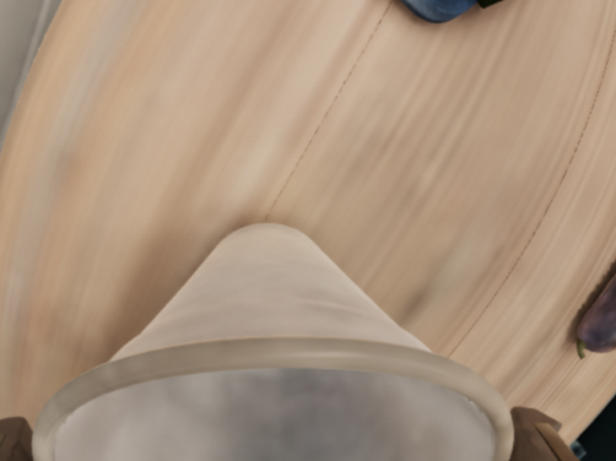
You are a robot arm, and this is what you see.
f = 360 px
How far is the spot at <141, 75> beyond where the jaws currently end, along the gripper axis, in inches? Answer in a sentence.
The approach-axis offset between the TCP and the spot at <141, 75> is 4.0 inches.

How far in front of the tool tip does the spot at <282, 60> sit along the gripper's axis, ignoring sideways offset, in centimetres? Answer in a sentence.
The along-axis distance from the fingertips to the spot at <282, 60> works out to 10.3 centimetres.

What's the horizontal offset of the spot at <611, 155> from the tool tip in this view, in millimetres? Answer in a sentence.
Measured left/right from the fingertips, the spot at <611, 155> sits 238 millimetres to the right.

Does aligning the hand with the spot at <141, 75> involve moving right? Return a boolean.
false

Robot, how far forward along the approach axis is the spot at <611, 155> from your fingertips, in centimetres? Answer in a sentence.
The fingertips would draw even with the spot at <611, 155> after a forward move of 10.3 centimetres.

